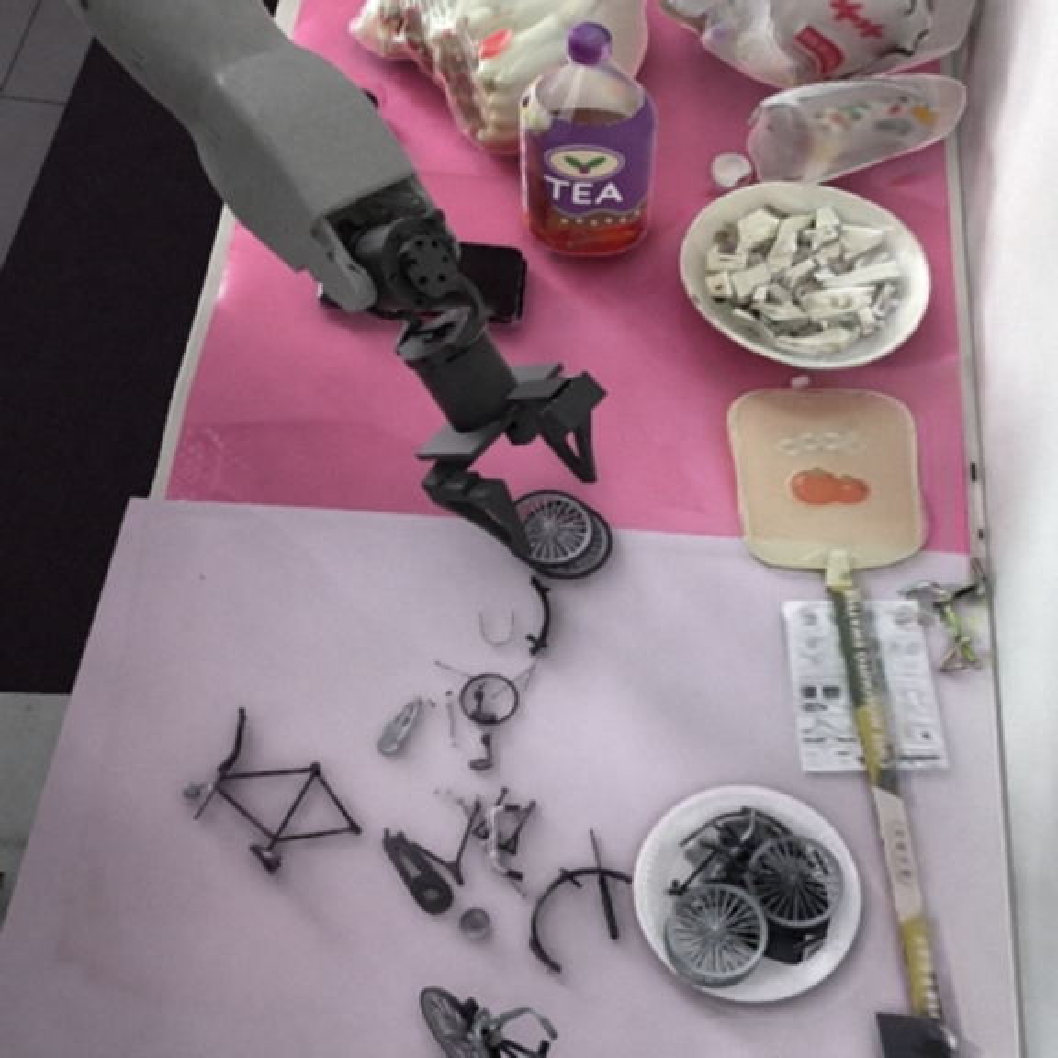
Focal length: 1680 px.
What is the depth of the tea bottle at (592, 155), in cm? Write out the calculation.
True size ≈ 10.4 cm
Opposite edges: (521, 155), (653, 155)
Size in pixels = 653 - 521 = 132 px
Distance = focal length × true size / size in pixels = 1680 × 10.4 / 132 = 132.4 cm
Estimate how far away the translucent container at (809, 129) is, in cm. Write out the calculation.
True size ≈ 20.1 cm
Opposite edges: (747, 149), (965, 95)
Size in pixels = √((965 - 747)² + (149 - 95)²) = 225 px
Distance = focal length × true size / size in pixels = 1680 × 20.1 / 225 = 150.1 cm
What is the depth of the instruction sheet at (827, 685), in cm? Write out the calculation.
True size ≈ 4.0 cm
Opposite edges: (793, 689), (848, 683)
Size in pixels = √((848 - 793)² + (689 - 683)²) = 55 px
Distance = focal length × true size / size in pixels = 1680 × 4.0 / 55 = 122.2 cm
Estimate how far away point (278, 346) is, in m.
1.31
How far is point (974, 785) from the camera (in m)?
1.16
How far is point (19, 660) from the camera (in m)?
1.95
